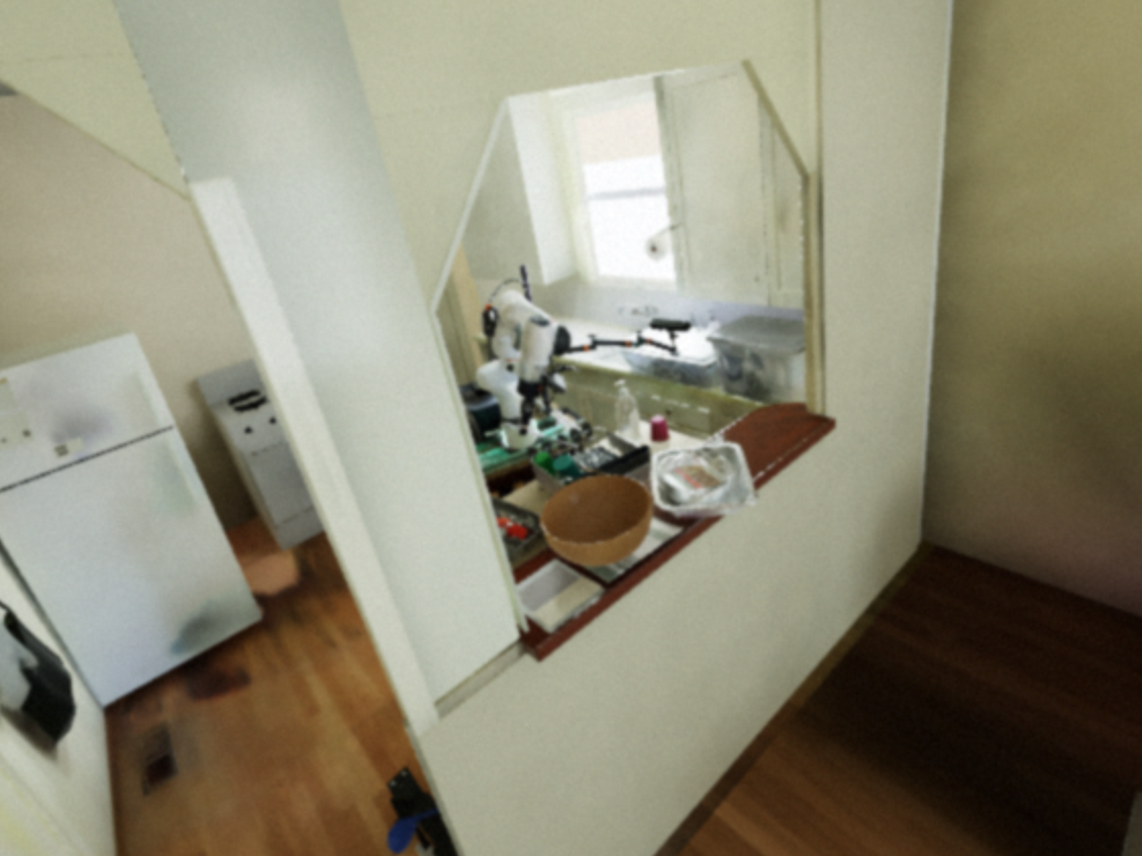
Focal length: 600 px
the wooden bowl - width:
0.3 meters
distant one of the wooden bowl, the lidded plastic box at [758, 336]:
the lidded plastic box
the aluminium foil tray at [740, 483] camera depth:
1.6 meters
